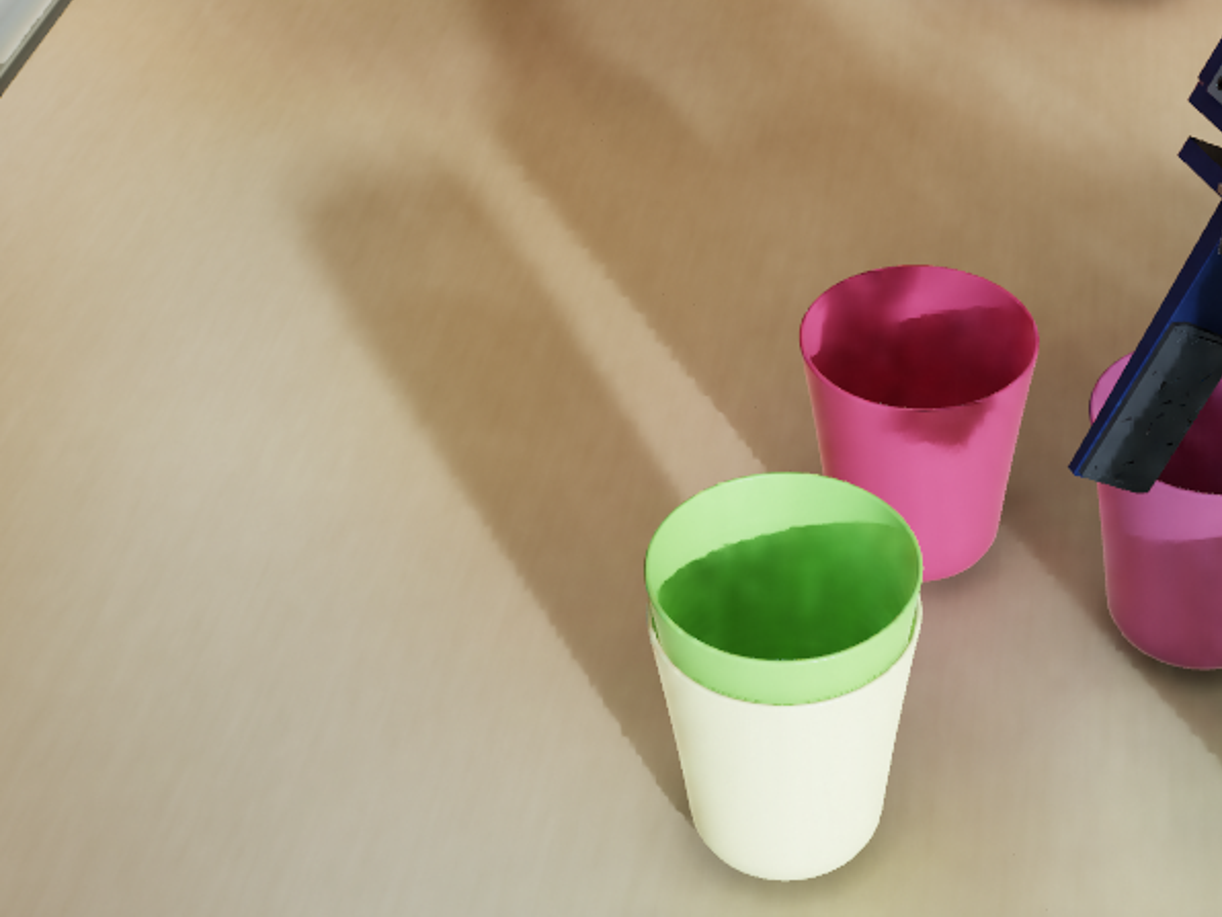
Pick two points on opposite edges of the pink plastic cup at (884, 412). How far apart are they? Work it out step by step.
True size ≈ 6.9 cm
Edges: (810, 395), (1016, 443)
Size in the image = √((1016 - 810)² + (443 - 395)²) = 212 px
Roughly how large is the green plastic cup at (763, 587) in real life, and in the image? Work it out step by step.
True size ≈ 7.6 cm
Edges: (646, 587), (920, 587)
Size in the image = 920 - 646 = 274 px
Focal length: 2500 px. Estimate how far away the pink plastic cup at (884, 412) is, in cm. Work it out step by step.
Depth = focal length · true size / size in the image = 2500 · 6.9 / 212 = 81.4 cm
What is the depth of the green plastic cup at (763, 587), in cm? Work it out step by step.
Depth = focal length · true size / size in the image = 2500 · 7.6 / 274 = 69.3 cm
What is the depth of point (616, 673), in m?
0.797
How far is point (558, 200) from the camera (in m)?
1.021
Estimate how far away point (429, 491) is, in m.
0.872
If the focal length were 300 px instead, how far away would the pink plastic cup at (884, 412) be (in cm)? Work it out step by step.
Depth = focal length · true size / size in the image = 300 · 6.9 / 212 = 9.8 cm
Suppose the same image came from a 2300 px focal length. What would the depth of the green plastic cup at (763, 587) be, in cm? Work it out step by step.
Depth = focal length · true size / size in the image = 2300 · 7.6 / 274 = 63.8 cm
